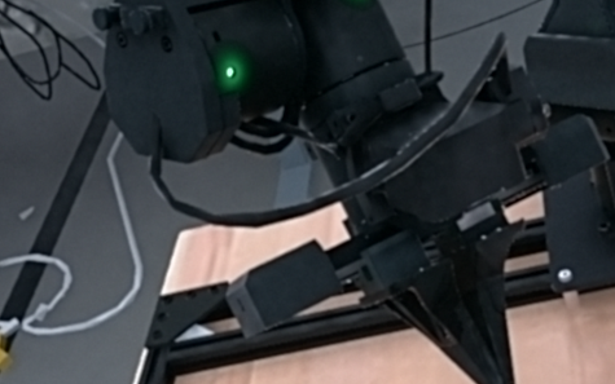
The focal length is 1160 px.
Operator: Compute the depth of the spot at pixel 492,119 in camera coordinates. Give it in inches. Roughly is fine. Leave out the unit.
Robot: 18
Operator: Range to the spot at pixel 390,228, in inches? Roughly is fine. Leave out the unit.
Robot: 20
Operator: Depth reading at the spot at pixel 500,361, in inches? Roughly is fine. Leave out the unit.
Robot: 20
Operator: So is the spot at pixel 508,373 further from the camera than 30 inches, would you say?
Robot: No.
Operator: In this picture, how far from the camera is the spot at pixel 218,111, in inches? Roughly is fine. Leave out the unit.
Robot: 18
